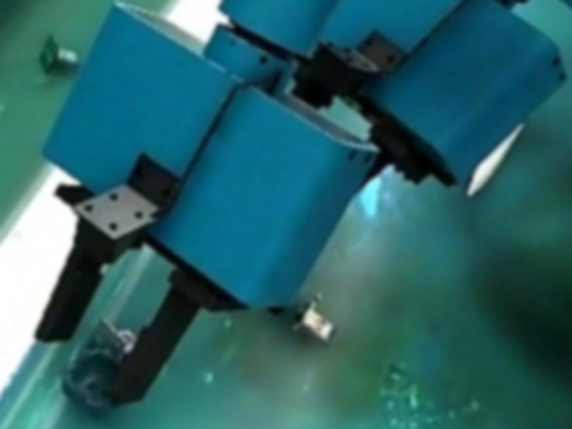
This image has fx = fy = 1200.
<question>Is it the case that the dark square housing at (100,371) is closer to the camera than pixel (199,214)?
A. No B. Yes</question>
<answer>A</answer>
<question>what depth is pixel (174,130) at
A. 545 millimetres B. 270 millimetres C. 384 millimetres D. 190 millimetres</question>
<answer>A</answer>
<question>Is it pixel (36,214) or pixel (166,62) that's farther from the camera?
A. pixel (36,214) B. pixel (166,62)</question>
<answer>A</answer>
<question>Give me the range from the camera to pixel (31,260).
A. 674 millimetres B. 462 millimetres C. 983 millimetres</question>
<answer>A</answer>
<question>Give me the direct distance from the dark square housing at (100,371) to pixel (199,214).
A. 131 millimetres B. 69 millimetres</question>
<answer>A</answer>
